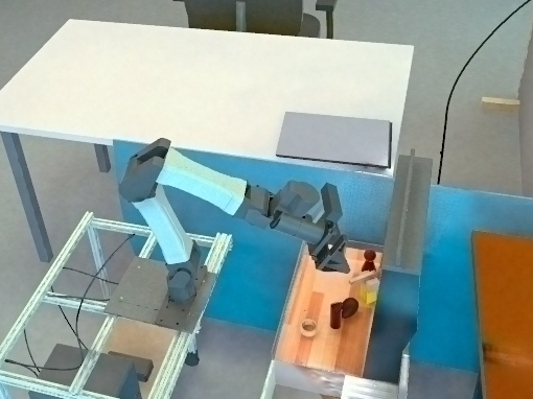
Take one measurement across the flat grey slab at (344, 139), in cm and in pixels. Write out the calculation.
True size: about 30.8 cm
Opposite edges: (280, 133), (391, 144)
Size in the image = sqrt((391 - 280)^2 + (144 - 133)^2) = 112 px
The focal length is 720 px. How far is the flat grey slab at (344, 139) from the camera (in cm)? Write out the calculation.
Distance = focal length * true size / size in the image = 720 * 30.8 / 112 = 198.0 cm
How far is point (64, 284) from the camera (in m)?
2.61
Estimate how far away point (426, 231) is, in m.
1.88
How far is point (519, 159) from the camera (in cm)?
297.1
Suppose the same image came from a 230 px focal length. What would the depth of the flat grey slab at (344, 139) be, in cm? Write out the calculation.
Distance = focal length * true size / size in the image = 230 * 30.8 / 112 = 63.2 cm
